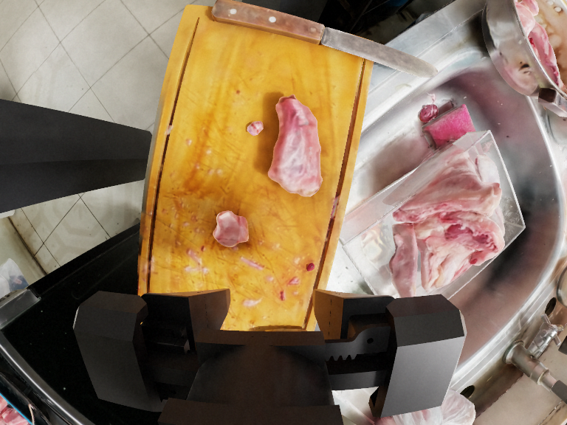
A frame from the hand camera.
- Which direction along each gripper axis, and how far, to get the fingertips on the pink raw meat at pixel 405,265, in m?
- Right by 0.187 meters, then down by 0.047 meters, then forward by 0.188 meters.
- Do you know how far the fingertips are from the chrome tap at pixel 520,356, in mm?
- 408 millimeters.
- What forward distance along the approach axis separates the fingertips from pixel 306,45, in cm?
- 5.5 centimeters.
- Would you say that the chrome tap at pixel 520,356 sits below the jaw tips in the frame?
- Yep.
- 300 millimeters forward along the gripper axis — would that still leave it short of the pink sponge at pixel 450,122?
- Nope.
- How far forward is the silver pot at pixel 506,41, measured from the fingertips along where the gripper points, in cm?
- 3.5 centimeters.
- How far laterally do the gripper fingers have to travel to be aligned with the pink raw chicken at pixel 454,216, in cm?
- Right by 21.5 centimeters.
